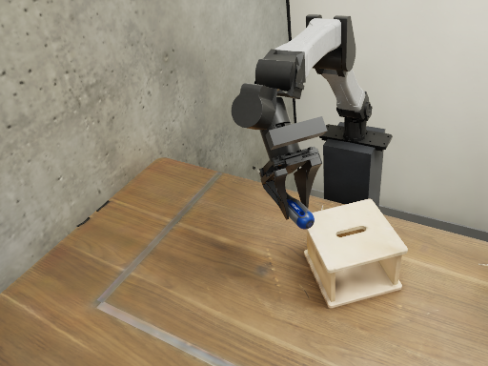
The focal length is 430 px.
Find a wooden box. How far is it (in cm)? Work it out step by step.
Position in the image: (356, 241)
Edge pixels: (343, 204), (368, 298)
Size in pixels = √((368 - 343)² + (298 - 204)²) = 97 px
Actual size ≈ 18.4 cm
Distance = focal length · actual size / size in pixels = 430 · 18.4 / 97 = 81.6 cm
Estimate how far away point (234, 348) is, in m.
0.77
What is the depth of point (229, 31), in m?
1.47
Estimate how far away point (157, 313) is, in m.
0.85
